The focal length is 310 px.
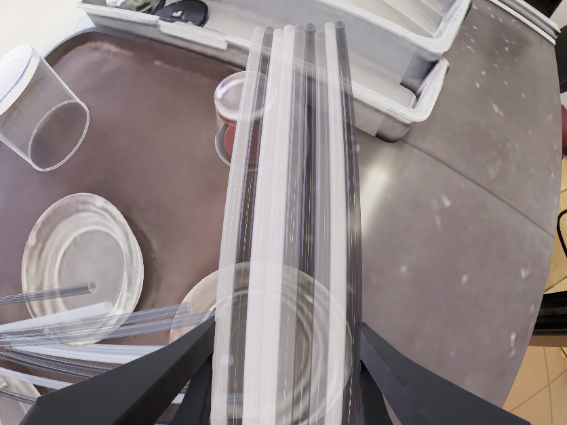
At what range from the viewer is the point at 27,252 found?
16.8 centimetres

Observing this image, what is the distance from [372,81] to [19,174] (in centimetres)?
35.3

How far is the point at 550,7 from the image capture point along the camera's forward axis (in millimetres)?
280

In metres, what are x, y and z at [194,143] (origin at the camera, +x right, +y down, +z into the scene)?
(-0.070, -0.054, 0.228)

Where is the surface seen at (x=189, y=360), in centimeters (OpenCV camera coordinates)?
(-2.6, 4.1, 7.4)

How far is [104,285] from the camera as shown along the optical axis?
0.187 metres

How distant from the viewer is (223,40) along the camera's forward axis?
0.208 metres

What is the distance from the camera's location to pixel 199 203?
8.39 inches

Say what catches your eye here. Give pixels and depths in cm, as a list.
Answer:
- clear tube (340, 245): 10.7 cm

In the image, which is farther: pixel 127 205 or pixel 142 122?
pixel 142 122

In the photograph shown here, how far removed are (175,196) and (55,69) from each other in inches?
10.14

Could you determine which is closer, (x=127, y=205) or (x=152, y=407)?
(x=152, y=407)

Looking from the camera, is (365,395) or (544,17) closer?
(365,395)

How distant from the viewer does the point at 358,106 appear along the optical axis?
21.0cm

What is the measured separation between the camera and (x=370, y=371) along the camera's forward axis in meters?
0.081

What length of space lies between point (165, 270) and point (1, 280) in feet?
0.588

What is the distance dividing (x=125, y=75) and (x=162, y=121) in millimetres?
84

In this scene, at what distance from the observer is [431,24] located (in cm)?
26.3
